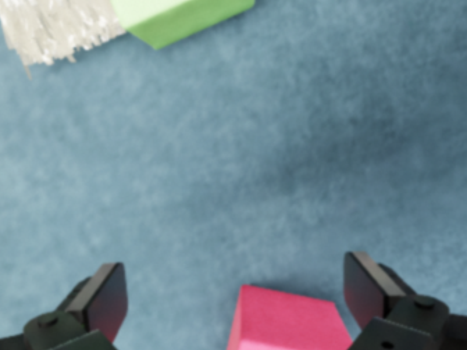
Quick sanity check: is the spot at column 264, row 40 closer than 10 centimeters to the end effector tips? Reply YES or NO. NO.
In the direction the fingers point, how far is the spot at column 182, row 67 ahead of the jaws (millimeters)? 114 millimeters.
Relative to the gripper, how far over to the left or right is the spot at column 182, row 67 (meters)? Left by 0.033 meters.
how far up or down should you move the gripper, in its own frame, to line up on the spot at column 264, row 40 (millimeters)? Up by 109 millimeters.
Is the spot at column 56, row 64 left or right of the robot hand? Left.
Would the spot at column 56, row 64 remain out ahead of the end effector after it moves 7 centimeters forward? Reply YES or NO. YES.
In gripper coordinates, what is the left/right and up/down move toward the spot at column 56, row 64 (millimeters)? Left by 117 millimeters, then up by 95 millimeters.
